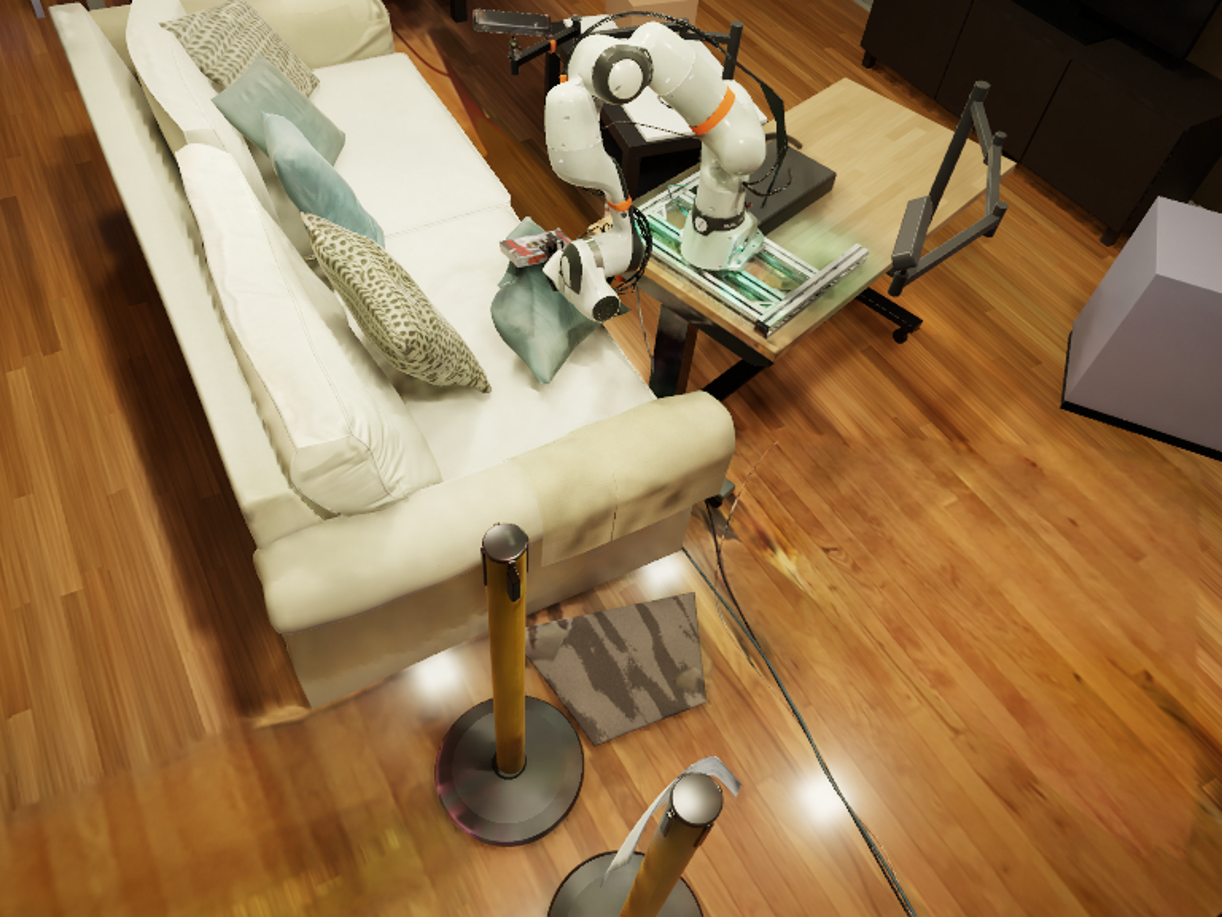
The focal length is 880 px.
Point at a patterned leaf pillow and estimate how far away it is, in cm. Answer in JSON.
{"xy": [422, 347], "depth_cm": 189.2}
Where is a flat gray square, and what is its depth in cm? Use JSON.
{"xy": [624, 663], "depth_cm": 227.8}
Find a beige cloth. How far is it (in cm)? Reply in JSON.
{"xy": [573, 467], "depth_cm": 186.5}
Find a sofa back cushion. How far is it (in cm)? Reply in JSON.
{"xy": [331, 403], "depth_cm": 165.0}
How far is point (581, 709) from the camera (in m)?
2.203
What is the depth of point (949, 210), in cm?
241.1
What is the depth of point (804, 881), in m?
2.018
